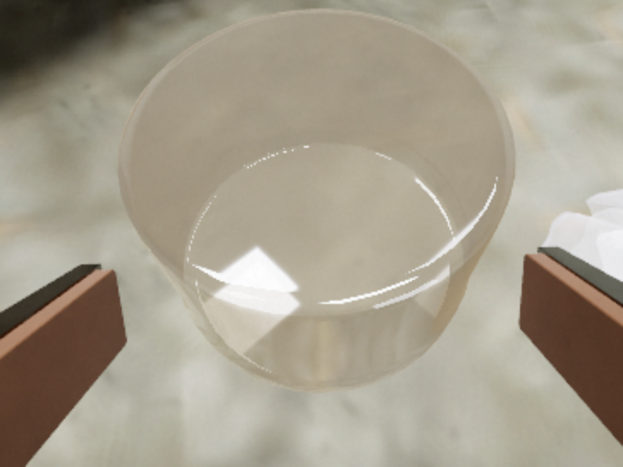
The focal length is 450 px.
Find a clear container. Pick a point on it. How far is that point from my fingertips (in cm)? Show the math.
Where the fingertips would meet: pixel (322, 299), depth ≈ 8.4 cm
Clear container: pixel (333, 213), depth ≈ 9.2 cm
Forward = object depth − fingertip depth = 9.2 − 8.4 = 0.8 cm
Right of the fingertips ≈ 0.2 cm
Down from the fingertips ≈ -1.6 cm
Distance = √(forward² + right² + down²) = √(0.8² + 0.2² + (-1.6)²) = 1.8 cm
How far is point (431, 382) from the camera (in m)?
0.134
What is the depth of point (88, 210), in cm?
16.5
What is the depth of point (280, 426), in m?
0.128
